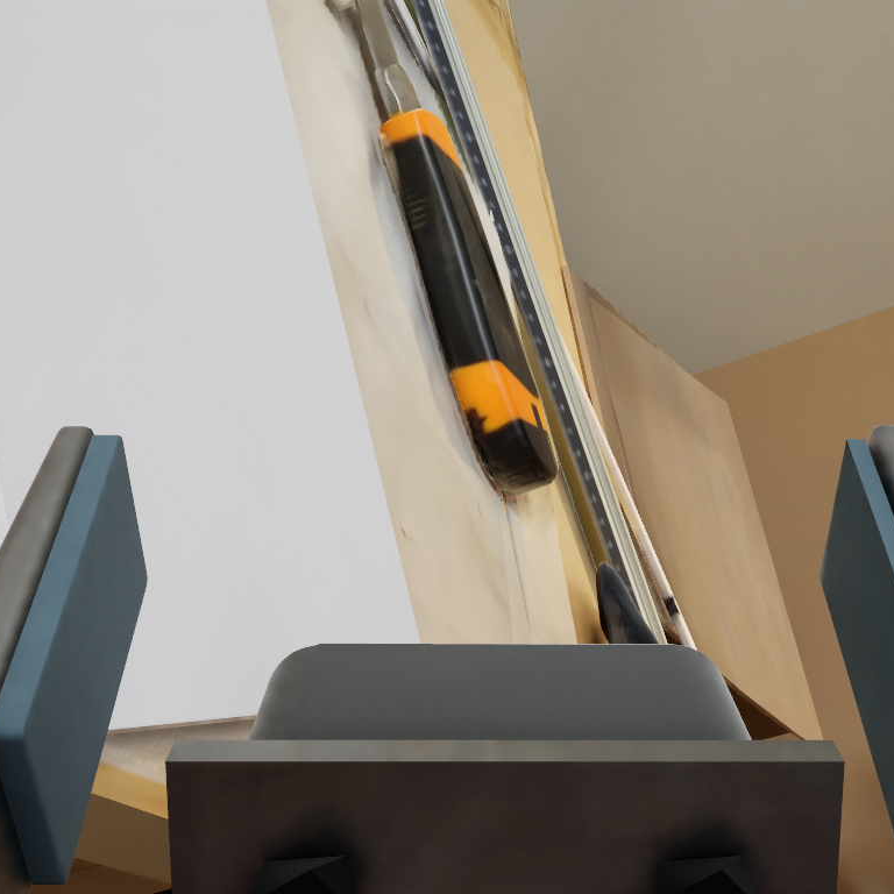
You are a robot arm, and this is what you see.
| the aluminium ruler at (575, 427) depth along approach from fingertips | 33.9cm |
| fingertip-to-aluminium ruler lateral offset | Right by 4.1cm |
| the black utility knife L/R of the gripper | Left |
